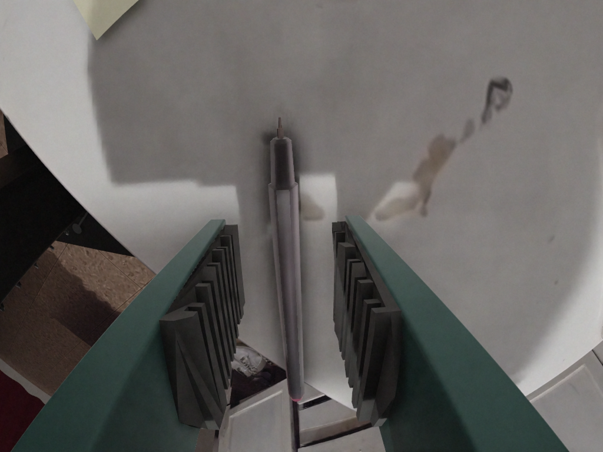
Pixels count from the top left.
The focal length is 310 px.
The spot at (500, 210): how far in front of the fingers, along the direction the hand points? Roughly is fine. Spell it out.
one inch

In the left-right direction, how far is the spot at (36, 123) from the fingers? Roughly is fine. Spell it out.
four inches left

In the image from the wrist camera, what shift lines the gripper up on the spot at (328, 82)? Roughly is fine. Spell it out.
zero inches right, then two inches up

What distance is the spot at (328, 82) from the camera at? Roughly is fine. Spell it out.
three inches

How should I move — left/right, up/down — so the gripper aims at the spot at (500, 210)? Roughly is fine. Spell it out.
three inches right, then zero inches up

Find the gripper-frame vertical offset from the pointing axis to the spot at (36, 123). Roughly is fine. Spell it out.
two inches up

